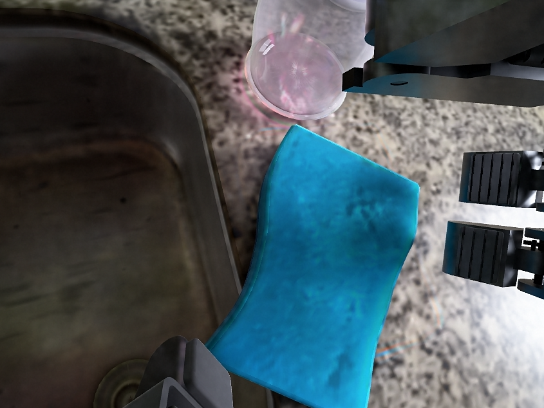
<question>Can you tell how far the blue sponge at (311, 297) is from the camera?
(A) 123.2 centimetres
(B) 13.2 centimetres
(C) 27.8 centimetres
(D) 58.5 centimetres</question>
<answer>B</answer>
<question>Quick one: depth of pixel (536, 195)?
(A) 13.2 centimetres
(B) 27.7 centimetres
(C) 6.3 centimetres</question>
<answer>A</answer>
<question>Let me know the depth of pixel (56, 124).
(A) 13.5 centimetres
(B) 28.4 centimetres
(C) 6.4 centimetres</question>
<answer>B</answer>
<question>How much distance separates the camera from pixel (366, 398)?
(A) 12.4 centimetres
(B) 24.7 centimetres</question>
<answer>A</answer>
<question>Which of pixel (396, 225) and pixel (157, 222) is the camera farther from?
(A) pixel (157, 222)
(B) pixel (396, 225)</question>
<answer>A</answer>
<question>Depth of pixel (70, 349) from the viewer?
(A) 49.4 centimetres
(B) 12.9 centimetres
(C) 25.2 centimetres
(D) 6.6 centimetres</question>
<answer>C</answer>
<question>What distance is pixel (291, 385) from the camera at?
(A) 11.9 centimetres
(B) 8.5 centimetres</question>
<answer>A</answer>
